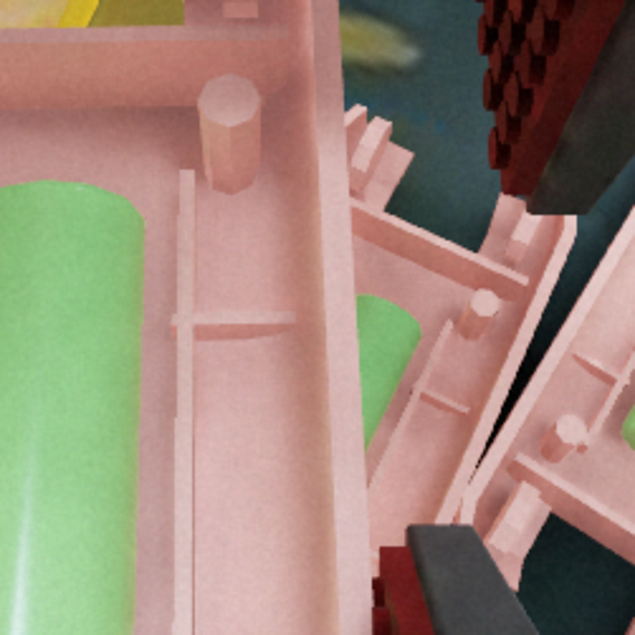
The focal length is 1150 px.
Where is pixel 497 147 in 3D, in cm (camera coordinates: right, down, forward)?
(1.3, -1.3, 8.5)

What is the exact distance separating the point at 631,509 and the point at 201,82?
124 mm

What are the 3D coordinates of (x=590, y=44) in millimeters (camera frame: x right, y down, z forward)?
(16, -16, 68)

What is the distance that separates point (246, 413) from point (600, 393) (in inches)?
4.73

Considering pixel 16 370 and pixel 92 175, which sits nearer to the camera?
pixel 16 370

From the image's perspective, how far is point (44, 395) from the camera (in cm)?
8.1

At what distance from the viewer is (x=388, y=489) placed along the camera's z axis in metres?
0.194

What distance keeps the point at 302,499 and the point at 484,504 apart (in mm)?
106

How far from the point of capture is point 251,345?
9.6 centimetres

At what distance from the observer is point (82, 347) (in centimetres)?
8.3

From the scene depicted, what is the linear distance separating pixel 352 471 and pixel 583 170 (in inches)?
1.04

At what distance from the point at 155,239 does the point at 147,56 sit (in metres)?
0.016

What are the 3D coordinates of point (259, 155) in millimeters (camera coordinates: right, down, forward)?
(-5, -14, 99)

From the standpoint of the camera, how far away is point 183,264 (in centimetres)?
9.4

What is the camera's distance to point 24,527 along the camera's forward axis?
7.7 centimetres

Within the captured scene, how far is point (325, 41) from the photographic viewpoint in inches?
3.60

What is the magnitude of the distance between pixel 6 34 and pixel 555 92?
0.047 m

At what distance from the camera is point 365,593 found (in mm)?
77

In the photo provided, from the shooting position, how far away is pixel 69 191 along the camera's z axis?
8.6cm
